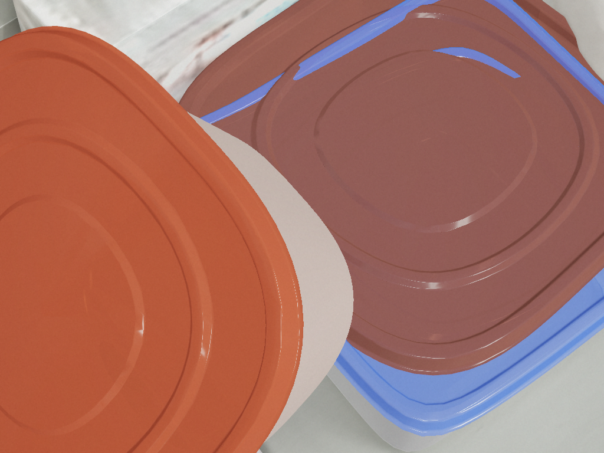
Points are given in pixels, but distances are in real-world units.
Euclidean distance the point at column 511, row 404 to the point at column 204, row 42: 0.198 m.
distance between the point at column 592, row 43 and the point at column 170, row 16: 0.169 m.
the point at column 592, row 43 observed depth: 0.530 m.
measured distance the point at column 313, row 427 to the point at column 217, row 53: 0.160 m.
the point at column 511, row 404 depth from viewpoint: 0.556 m.
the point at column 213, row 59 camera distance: 0.551 m.
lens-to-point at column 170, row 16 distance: 0.508 m.
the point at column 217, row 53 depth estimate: 0.550 m.
